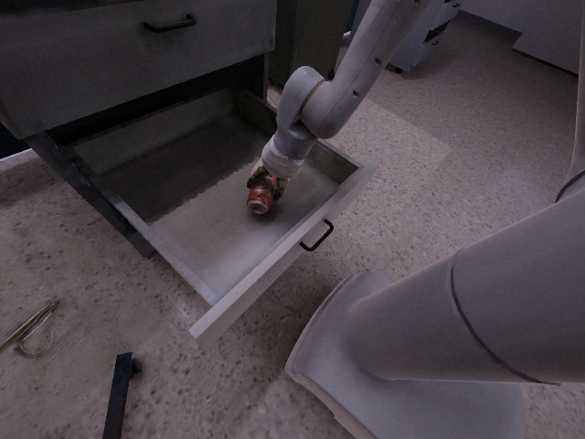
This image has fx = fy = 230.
the rolling table at x=130, y=368 depth (from camera) - 64.8 cm.
the point at x=371, y=363–the rolling table at x=130, y=368 distance - 65.9 cm.
closest to lens, the point at x=443, y=106 or the point at x=158, y=216 - The point at x=158, y=216.
how much farther the point at x=320, y=179 is than the point at x=178, y=206 - 11.9 cm.
